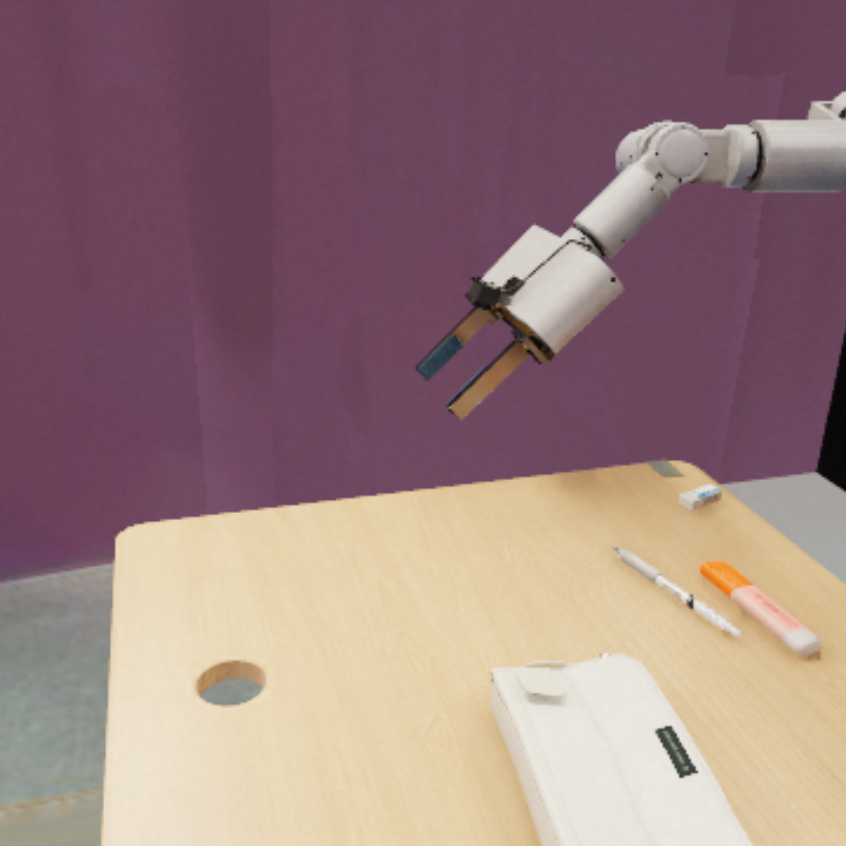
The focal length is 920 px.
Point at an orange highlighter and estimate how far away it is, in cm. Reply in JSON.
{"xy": [786, 626], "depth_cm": 69.5}
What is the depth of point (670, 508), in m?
0.891
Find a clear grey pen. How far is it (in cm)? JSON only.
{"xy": [652, 572], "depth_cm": 77.0}
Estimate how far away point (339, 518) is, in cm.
87.7
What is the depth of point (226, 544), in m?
0.834
